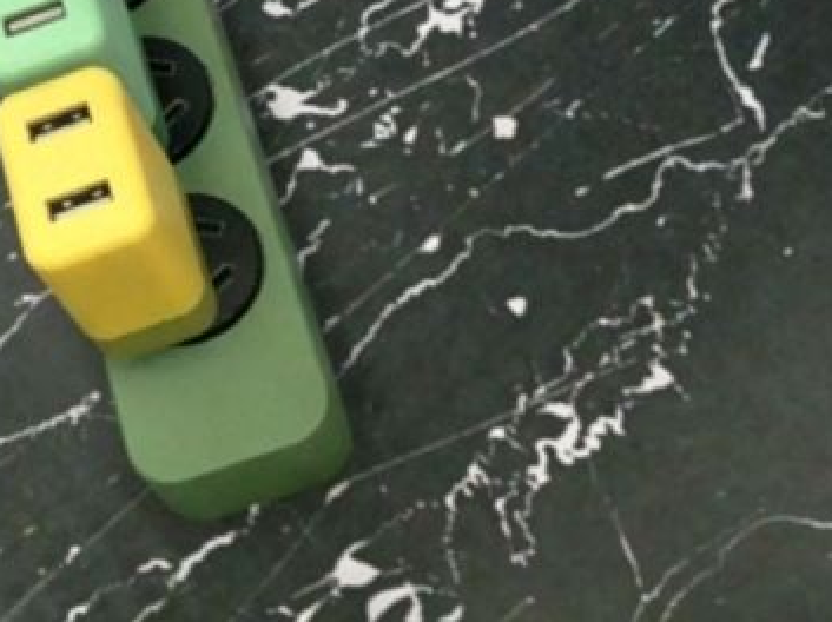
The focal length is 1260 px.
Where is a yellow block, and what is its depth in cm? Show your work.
Position in the image: (111, 283)
Edges: (56, 79), (147, 352)
Size in pixels = sqrt((147 - 56)^2 + (352 - 79)^2) = 288 px
True size: about 5.7 cm
Depth = focal length * true size / size in pixels = 1260 * 5.7 / 288 = 24.9 cm
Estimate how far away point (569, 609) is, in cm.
27.5
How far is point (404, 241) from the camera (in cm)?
30.7
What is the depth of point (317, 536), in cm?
28.7
